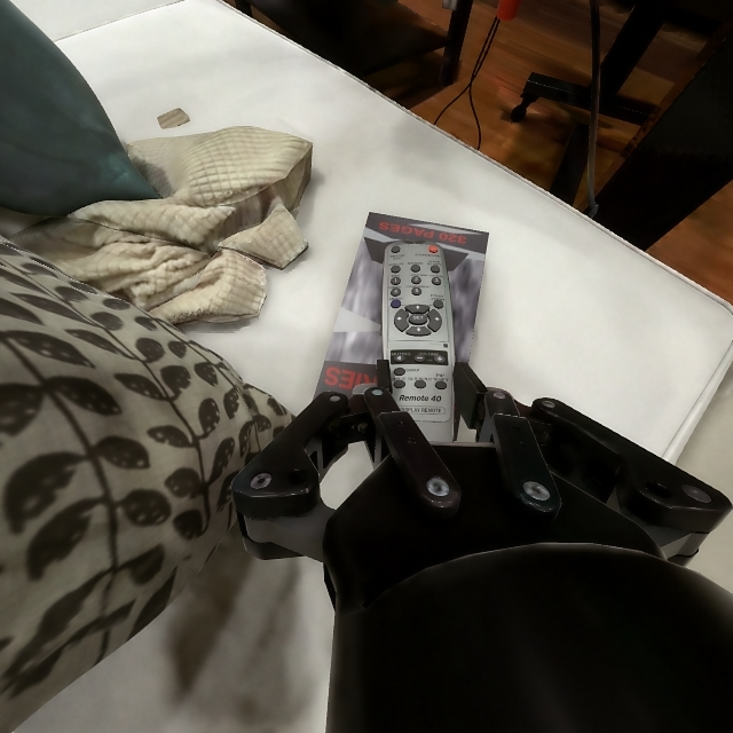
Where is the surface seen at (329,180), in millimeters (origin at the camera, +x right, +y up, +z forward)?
(-38, 189, 292)

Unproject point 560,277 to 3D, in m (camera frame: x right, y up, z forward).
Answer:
(0.173, 0.079, 0.257)

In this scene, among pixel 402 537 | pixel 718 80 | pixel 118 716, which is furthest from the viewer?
pixel 718 80

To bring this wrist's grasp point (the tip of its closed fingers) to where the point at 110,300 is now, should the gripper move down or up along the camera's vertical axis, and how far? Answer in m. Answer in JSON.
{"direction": "up", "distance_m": 0.040}

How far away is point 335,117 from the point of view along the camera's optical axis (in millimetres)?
326

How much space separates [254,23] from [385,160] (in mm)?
427

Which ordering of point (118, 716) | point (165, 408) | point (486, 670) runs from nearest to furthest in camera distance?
point (486, 670) < point (165, 408) < point (118, 716)

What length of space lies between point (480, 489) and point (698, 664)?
2.07 inches

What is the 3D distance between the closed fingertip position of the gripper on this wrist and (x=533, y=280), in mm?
164

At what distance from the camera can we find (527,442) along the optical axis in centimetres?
9.1

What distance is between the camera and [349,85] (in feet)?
1.215

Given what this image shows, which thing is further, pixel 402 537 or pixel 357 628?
pixel 402 537

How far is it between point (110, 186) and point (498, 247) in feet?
1.071

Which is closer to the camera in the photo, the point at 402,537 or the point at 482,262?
the point at 402,537

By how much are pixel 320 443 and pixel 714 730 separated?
0.093 meters

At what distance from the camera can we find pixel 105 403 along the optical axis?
0.324 ft

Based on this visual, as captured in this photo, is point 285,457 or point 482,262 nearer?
point 285,457

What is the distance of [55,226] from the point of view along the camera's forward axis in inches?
9.19

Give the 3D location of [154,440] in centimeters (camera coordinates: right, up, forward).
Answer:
(-8.0, -2.8, 10.8)

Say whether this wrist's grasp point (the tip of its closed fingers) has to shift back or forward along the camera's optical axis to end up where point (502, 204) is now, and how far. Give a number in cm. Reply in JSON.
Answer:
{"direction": "forward", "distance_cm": 11.1}

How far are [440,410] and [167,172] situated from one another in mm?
303

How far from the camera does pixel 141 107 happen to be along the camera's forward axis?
13.03 inches

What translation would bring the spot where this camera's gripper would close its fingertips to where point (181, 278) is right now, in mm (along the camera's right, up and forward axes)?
(-180, 75, 57)

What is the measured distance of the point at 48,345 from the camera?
0.093 m

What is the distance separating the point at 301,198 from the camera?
0.932 feet

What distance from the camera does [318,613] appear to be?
0.589ft

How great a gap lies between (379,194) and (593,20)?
0.261 m
